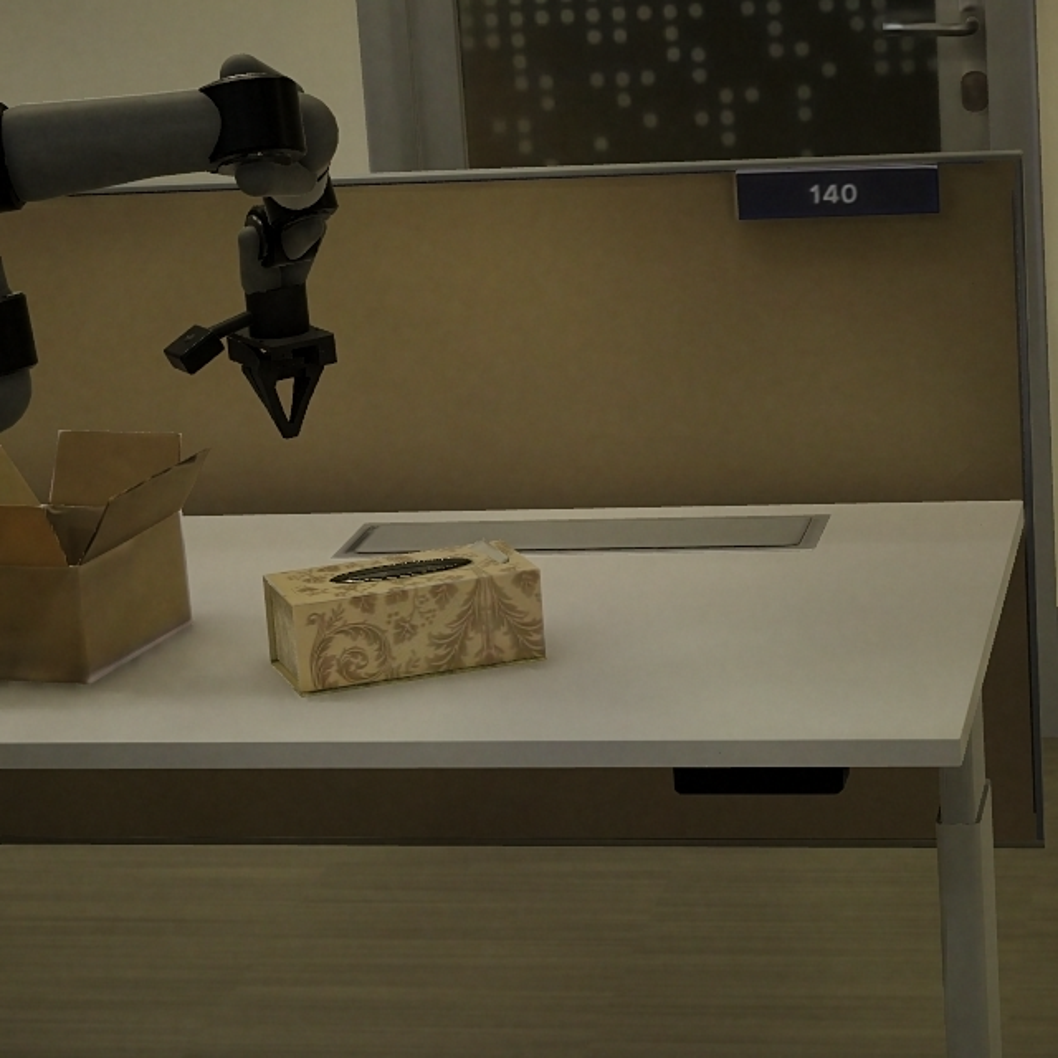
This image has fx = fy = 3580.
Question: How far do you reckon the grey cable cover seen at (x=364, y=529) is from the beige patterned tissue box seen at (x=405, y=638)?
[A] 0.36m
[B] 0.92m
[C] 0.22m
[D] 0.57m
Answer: D

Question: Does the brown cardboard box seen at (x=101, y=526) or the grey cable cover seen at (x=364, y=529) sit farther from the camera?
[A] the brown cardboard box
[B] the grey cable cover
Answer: B

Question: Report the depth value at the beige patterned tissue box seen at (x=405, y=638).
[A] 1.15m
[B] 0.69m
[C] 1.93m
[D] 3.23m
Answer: D

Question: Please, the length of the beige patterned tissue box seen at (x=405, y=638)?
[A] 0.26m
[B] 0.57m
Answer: A

